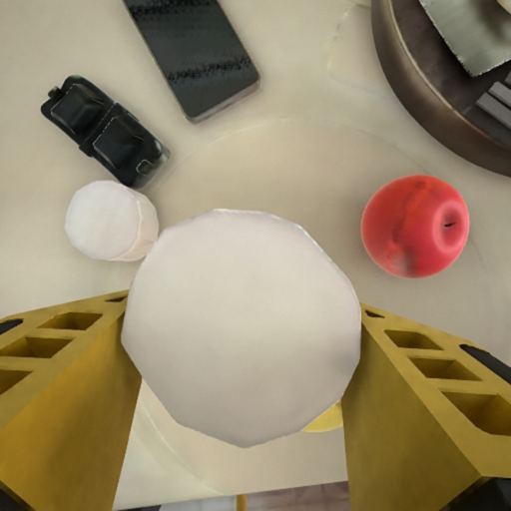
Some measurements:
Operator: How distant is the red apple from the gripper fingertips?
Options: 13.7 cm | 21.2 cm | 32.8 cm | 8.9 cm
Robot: 13.7 cm
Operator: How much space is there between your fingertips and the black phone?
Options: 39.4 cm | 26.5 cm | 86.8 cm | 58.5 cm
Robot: 26.5 cm
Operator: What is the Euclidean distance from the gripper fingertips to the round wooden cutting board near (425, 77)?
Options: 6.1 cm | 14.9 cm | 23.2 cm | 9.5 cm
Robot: 23.2 cm
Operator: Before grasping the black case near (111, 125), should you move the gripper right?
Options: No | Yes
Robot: No
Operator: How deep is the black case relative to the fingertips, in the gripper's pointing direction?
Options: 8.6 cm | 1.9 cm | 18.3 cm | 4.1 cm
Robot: 18.3 cm
